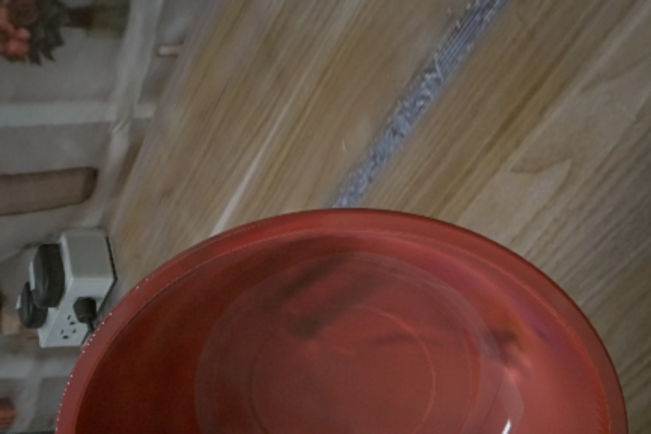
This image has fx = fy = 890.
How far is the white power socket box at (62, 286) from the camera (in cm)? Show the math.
Physical size ≈ 8.3 cm
Edges: (28, 271), (103, 305)
Size in pixels = √((103 − 28)² + (305 − 271)²) = 82 px
Distance from the camera = focal length × physical size / size in pixels = 890 × 8.3 / 82 = 90.1 cm
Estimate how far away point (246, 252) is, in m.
0.24
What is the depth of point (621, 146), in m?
0.38
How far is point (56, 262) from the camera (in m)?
0.89
